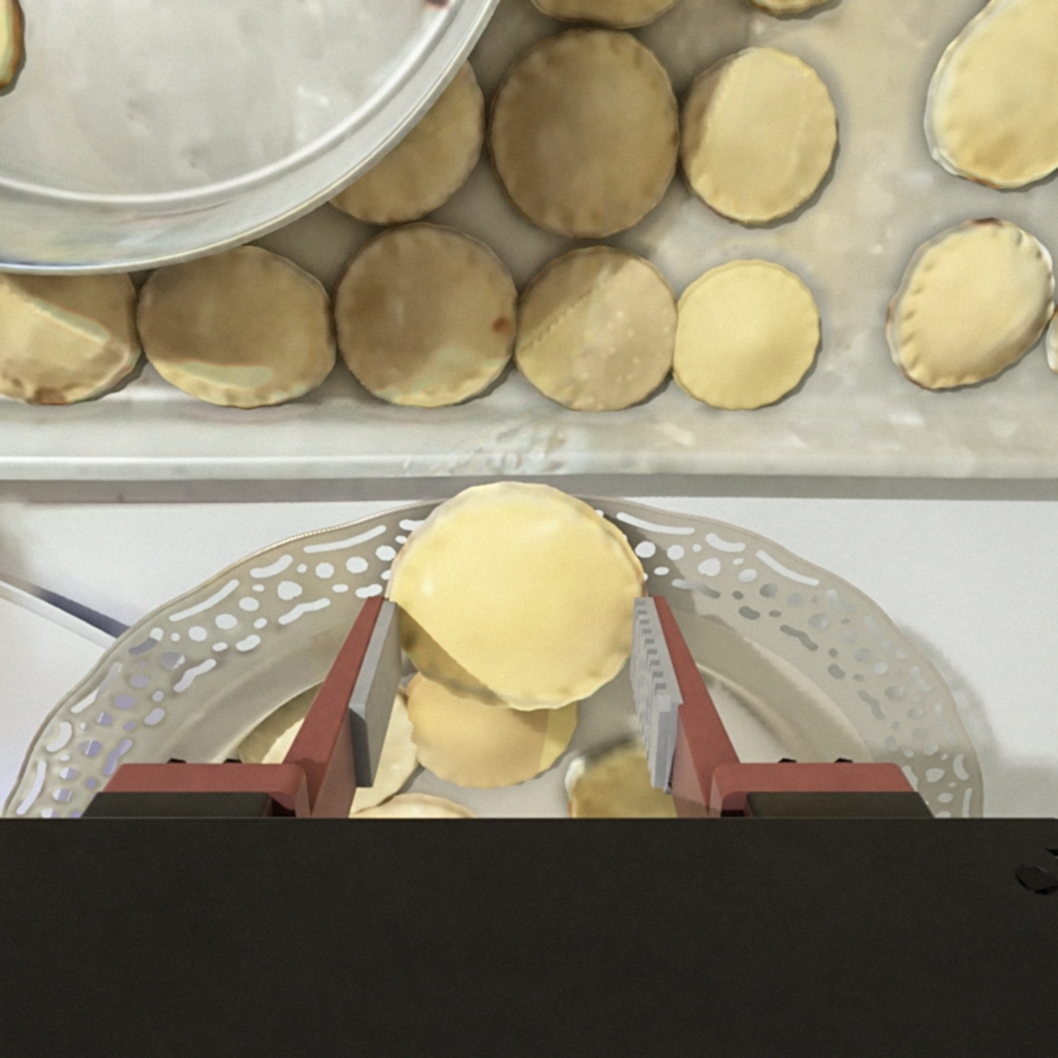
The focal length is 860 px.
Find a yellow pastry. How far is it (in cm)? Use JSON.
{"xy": [538, 594], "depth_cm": 18.0}
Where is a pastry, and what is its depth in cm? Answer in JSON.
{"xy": [600, 155], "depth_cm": 25.1}
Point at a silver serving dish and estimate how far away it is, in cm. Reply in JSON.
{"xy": [806, 720], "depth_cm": 23.9}
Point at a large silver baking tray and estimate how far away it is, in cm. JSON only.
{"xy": [881, 122], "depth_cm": 26.5}
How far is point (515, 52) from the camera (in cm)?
24.9
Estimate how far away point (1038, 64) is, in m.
0.25
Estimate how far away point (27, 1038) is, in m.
0.08
